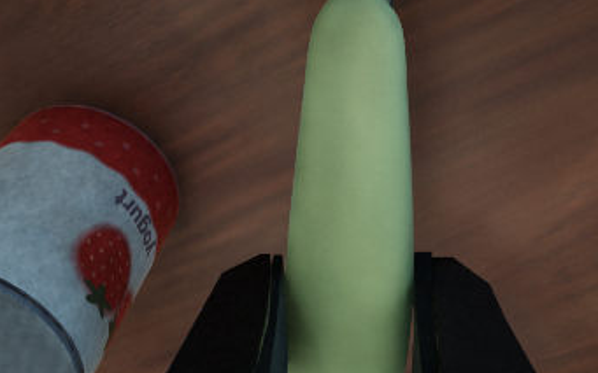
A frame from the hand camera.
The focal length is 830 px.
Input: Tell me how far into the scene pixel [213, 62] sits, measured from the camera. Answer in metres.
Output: 0.184 metres.
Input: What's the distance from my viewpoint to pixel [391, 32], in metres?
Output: 0.114 metres.
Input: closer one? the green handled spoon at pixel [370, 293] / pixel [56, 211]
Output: The green handled spoon at pixel [370, 293].
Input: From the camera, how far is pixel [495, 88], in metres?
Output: 0.173 metres.
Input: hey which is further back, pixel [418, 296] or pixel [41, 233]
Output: Pixel [41, 233].
